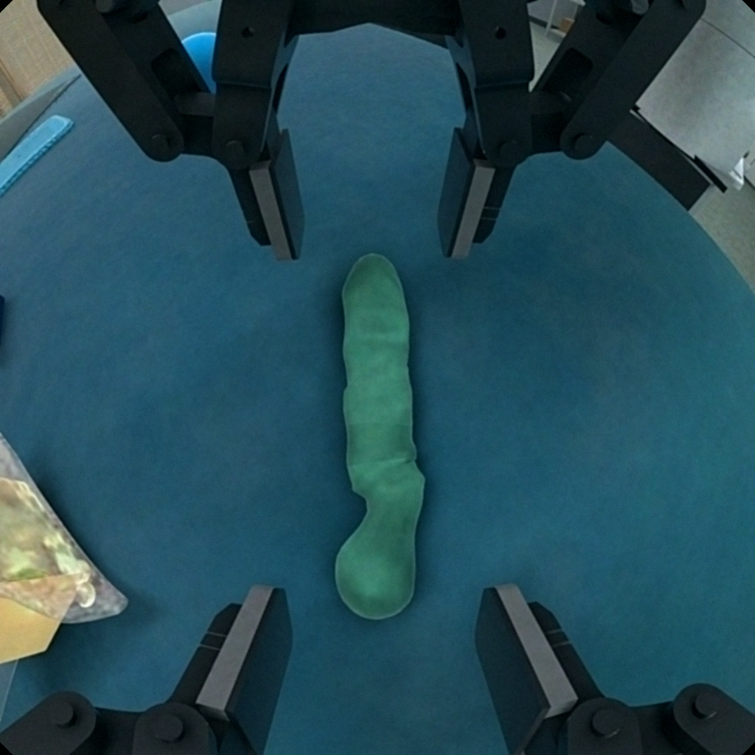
point (583, 74) offset from gripper (L/R) (cm)	right: 5.2
vertical fingertip jog to point (377, 479) in wrist frame (cm)	up: 2.3
point (377, 479) along-axis distance ahead of gripper (cm)	3.9
point (518, 553) separation from fingertips (cm)	6.5
